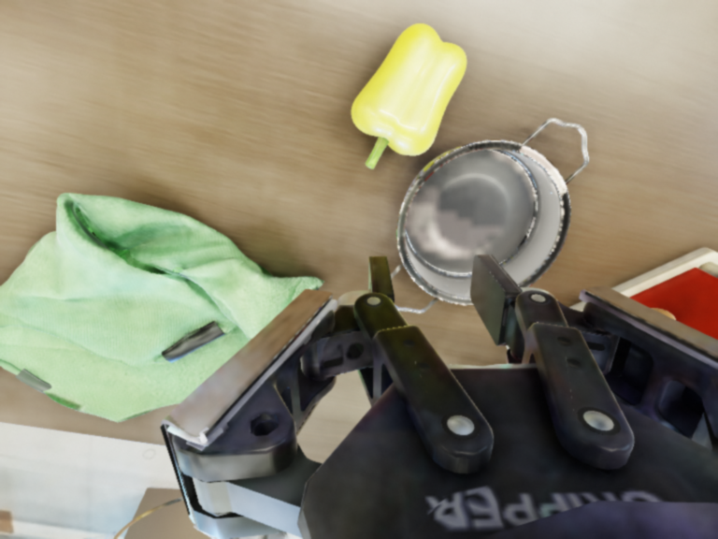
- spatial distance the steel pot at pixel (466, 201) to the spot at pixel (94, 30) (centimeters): 23
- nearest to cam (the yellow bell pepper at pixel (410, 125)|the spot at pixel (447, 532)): spot at pixel (447, 532)
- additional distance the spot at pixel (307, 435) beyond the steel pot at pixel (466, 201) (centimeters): 8
